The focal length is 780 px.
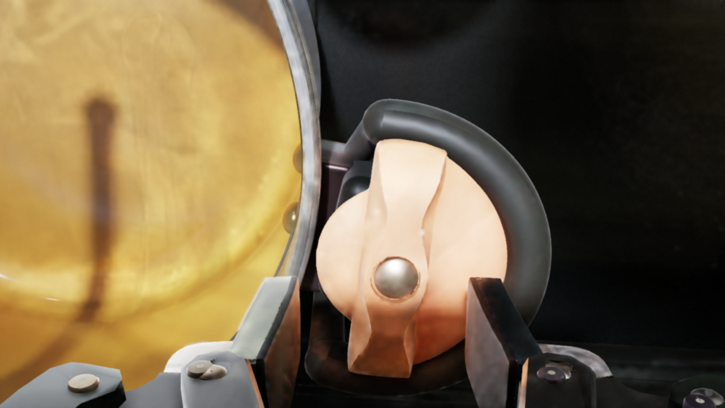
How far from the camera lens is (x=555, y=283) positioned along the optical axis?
0.380 m

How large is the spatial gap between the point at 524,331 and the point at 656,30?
240mm

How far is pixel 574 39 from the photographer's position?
342 mm

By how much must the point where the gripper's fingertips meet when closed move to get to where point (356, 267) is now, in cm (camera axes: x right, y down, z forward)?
(-0.6, -0.9, 2.5)

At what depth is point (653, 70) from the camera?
0.347m

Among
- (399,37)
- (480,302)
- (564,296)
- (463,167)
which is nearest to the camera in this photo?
(480,302)

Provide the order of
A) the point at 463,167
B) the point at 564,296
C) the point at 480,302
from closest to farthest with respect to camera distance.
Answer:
the point at 480,302, the point at 463,167, the point at 564,296

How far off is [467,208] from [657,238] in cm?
21.1

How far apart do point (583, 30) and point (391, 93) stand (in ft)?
0.290

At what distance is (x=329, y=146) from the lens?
9.20 inches

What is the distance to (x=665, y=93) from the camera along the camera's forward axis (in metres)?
0.350

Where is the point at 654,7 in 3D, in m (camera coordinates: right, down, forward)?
(0.127, -0.086, 0.338)

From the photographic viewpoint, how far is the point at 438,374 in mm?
209

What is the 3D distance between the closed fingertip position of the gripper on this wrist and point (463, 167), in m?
0.044

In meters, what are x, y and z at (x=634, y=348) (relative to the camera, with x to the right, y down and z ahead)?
(0.136, 0.072, 0.390)

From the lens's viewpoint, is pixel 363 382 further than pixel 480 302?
Yes

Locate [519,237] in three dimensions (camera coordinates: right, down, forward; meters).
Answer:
(0.039, 0.008, 0.196)

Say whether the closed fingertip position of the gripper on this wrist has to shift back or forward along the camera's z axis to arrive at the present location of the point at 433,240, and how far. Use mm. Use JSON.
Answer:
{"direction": "forward", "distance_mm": 23}

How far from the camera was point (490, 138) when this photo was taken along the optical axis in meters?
0.195

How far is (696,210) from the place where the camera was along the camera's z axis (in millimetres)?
368

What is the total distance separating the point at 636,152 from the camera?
359 mm

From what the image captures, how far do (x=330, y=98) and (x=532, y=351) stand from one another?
0.229 metres

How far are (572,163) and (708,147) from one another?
0.205 ft

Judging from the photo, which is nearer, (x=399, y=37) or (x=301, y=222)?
(x=301, y=222)

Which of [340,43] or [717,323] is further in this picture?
[717,323]

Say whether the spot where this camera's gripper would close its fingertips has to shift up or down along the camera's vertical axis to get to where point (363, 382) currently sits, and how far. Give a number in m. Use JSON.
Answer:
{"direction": "down", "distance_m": 0.024}

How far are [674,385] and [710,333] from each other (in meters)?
0.297
